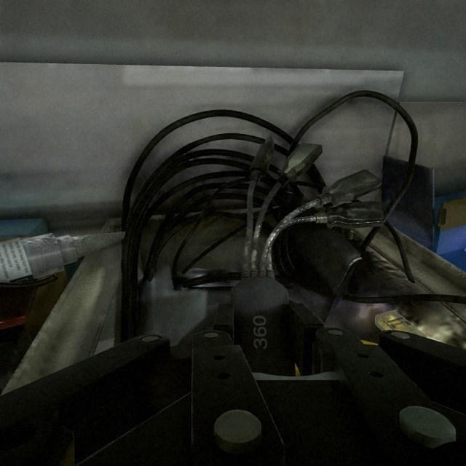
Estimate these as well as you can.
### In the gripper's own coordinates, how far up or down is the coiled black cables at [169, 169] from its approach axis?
Up by 8.8 centimeters

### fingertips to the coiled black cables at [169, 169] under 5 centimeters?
No

